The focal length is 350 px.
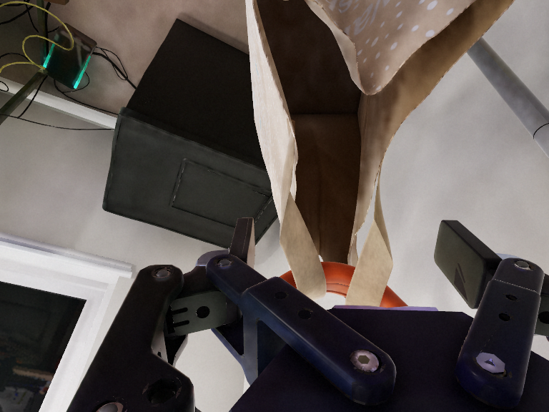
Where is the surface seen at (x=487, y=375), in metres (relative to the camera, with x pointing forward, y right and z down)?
(0.067, 0.041, 0.033)

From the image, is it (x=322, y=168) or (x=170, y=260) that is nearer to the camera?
(x=322, y=168)

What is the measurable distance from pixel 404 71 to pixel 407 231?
606 mm

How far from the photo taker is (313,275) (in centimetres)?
19.3

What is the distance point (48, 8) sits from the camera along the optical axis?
1.42 metres

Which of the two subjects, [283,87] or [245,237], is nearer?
[245,237]

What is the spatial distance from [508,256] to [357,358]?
0.09 metres

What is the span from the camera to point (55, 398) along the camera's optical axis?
1.13 meters

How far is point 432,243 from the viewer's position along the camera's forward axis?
0.70 m

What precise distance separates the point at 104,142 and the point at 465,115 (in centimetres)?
159.0

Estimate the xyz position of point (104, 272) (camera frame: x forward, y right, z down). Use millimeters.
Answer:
(1331, -653, 254)

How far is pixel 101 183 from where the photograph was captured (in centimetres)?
156.6

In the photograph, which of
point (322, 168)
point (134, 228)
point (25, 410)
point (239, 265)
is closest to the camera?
point (239, 265)

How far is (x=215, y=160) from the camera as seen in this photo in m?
1.09

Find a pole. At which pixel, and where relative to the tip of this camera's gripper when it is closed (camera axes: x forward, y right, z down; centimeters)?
[530,106], offset (24.3, 27.3, -12.8)

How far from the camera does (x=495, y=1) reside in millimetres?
156

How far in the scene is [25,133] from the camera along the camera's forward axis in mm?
1557

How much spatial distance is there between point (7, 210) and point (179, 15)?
102.7 centimetres
